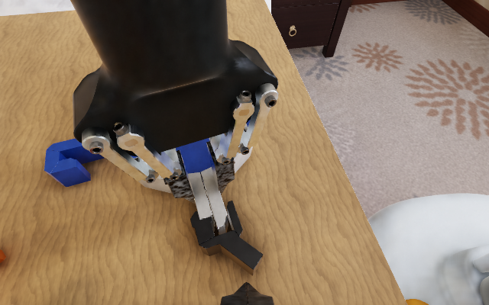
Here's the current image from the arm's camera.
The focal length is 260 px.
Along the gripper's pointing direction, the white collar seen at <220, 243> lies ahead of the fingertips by 18 mm.
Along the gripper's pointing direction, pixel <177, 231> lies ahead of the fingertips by 46 mm.
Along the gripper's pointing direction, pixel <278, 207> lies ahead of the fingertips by 57 mm.
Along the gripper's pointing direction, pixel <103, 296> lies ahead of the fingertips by 23 mm.
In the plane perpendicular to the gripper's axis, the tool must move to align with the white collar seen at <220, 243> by 18 mm left and 21 mm up.
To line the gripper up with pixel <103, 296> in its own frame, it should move 99 mm left and 16 mm down.
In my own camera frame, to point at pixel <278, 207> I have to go up.
